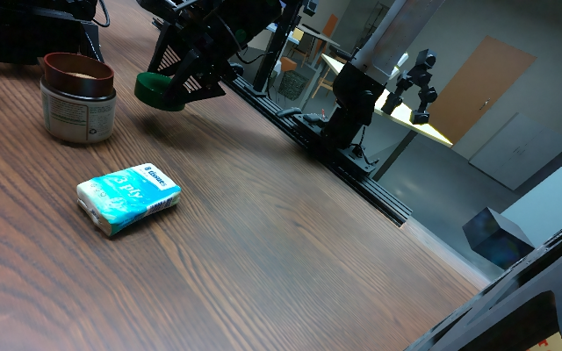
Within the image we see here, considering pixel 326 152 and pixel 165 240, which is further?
pixel 326 152

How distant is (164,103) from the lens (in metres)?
0.336

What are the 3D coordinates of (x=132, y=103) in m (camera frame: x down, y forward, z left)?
(-0.115, 0.409, 0.239)

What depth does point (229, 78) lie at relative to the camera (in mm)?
351

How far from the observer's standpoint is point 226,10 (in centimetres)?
32.7

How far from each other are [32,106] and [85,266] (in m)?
0.242

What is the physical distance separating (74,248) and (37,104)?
0.227 meters

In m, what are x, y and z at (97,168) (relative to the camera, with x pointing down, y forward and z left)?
(-0.008, 0.284, 0.204)

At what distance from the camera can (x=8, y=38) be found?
1.042ft

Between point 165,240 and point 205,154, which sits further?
point 205,154

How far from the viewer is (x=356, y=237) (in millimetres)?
390

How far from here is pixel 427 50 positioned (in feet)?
4.032

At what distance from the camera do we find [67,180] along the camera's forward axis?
25.6 cm

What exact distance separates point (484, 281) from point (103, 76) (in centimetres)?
66.5

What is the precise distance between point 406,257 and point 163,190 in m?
0.368

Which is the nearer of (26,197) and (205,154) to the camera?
(26,197)

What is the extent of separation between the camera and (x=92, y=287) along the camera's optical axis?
0.196 metres
